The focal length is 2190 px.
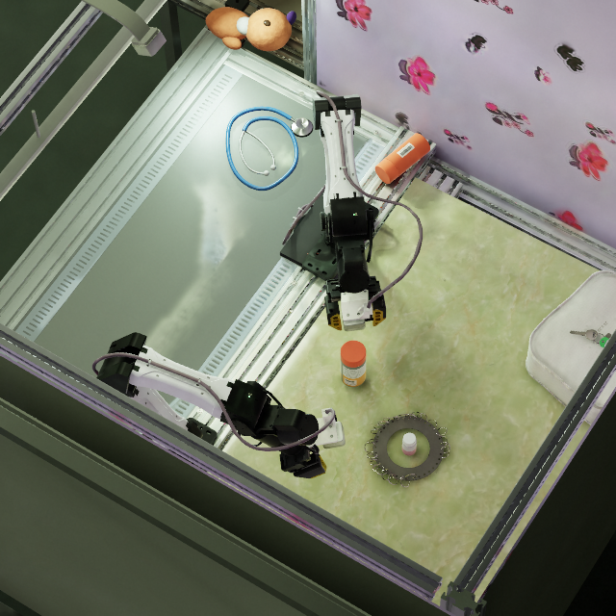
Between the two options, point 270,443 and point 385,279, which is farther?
point 385,279

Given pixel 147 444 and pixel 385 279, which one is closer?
pixel 147 444

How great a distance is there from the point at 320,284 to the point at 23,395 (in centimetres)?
122.4

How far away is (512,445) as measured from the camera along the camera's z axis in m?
4.334

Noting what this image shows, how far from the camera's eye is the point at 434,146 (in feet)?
15.353

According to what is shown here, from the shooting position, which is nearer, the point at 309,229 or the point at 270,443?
the point at 270,443

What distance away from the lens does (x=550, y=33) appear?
4138mm

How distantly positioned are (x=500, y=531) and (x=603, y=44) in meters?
1.246

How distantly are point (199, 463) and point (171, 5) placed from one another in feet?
6.557

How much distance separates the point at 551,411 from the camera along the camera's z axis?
14.331 feet

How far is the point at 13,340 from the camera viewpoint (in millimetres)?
3341

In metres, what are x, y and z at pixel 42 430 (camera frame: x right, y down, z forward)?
(-0.394, 0.182, 3.257)

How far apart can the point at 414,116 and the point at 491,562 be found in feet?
5.521

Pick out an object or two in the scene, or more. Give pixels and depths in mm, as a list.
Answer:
- orange bottle (404, 160): 4612 mm
- orange plush toy (276, 33): 4731 mm
- grey ring (397, 423): 4353 mm
- jar (356, 379): 4372 mm
- stethoscope (305, 126): 4680 mm

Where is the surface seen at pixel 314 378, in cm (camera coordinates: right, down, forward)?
(1.3, 14.2, 441.3)

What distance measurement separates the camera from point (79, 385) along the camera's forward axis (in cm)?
329.2

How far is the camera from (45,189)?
5.563m

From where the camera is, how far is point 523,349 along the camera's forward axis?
174.65 inches
